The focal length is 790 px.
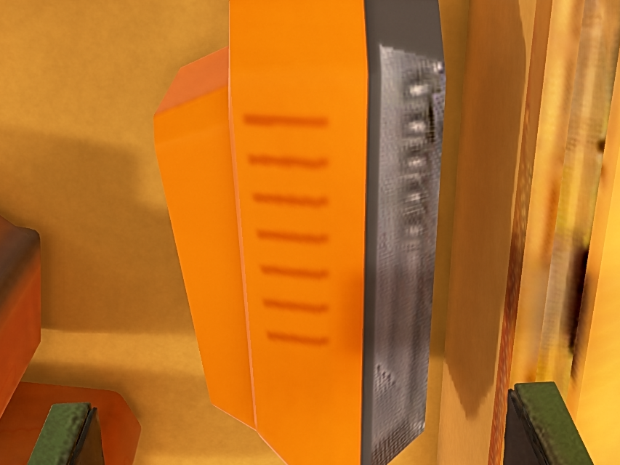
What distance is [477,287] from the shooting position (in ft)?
0.831

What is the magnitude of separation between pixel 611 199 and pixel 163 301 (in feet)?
0.560

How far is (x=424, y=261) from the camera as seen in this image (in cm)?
19.5

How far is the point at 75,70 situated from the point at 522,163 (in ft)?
0.487

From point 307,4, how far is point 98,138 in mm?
118

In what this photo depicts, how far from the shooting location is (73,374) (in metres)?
0.309

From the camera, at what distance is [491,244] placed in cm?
23.5

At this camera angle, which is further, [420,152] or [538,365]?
[538,365]

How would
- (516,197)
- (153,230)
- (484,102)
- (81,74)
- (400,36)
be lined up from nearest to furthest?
(400,36)
(516,197)
(484,102)
(81,74)
(153,230)

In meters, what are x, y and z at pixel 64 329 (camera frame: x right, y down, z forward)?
(-0.094, 0.037, 0.301)

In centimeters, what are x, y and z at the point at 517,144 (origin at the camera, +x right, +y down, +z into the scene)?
(5.5, -2.3, 20.7)

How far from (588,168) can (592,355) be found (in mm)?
49

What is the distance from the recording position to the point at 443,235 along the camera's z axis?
11.35 inches

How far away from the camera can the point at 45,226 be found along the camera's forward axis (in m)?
0.283

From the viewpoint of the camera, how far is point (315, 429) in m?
0.212

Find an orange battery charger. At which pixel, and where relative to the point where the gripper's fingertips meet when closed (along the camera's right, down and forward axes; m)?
(329,159), offset (0.006, -0.052, 0.022)

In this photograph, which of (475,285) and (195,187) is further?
(475,285)

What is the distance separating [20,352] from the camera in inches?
10.41
